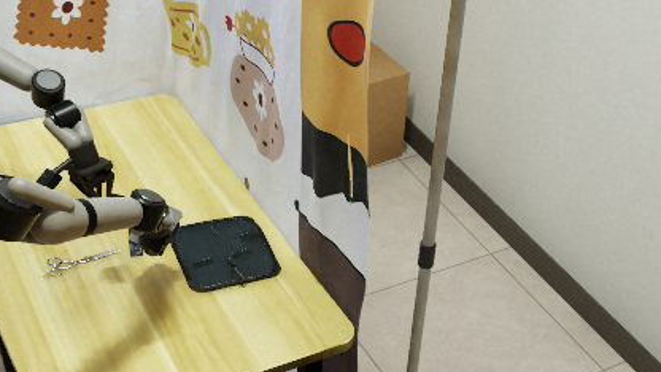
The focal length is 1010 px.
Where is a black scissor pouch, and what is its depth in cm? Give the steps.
Location: (199, 258)
Endpoints: (178, 261), (269, 246)
Span in pixels = √((269 - 178)² + (261 - 246)²) = 92 px
Real span ≈ 19.1 cm
Distance from the camera = focal length × real span / span in pixels = 1010 × 19.1 / 92 = 209.7 cm
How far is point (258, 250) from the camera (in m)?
2.131
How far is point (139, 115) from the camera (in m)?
2.491
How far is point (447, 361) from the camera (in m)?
2.993
